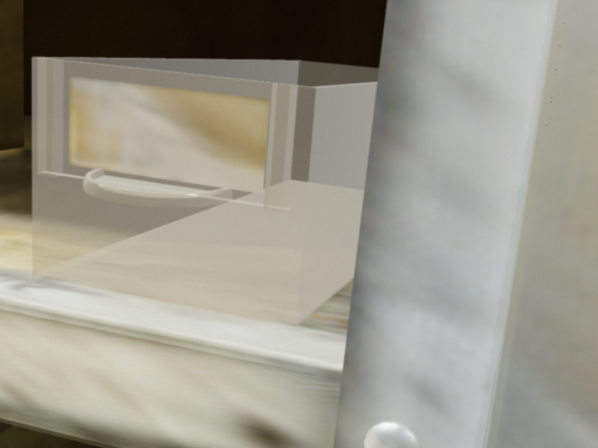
distance from the surface at x=262, y=156 to the surface at x=18, y=47 is roughly 12 inches
Of the surface at x=114, y=107 and the surface at x=18, y=47, the camera is closer to the surface at x=114, y=107.
The estimated depth of the surface at x=156, y=142 from the camera is 9 inches.
The surface at x=134, y=100 has a depth from the camera of 9 inches.
In this image, the depth of the surface at x=161, y=156 is roughly 9 inches.
The z-distance from the camera to the surface at x=221, y=160 is 9 inches.
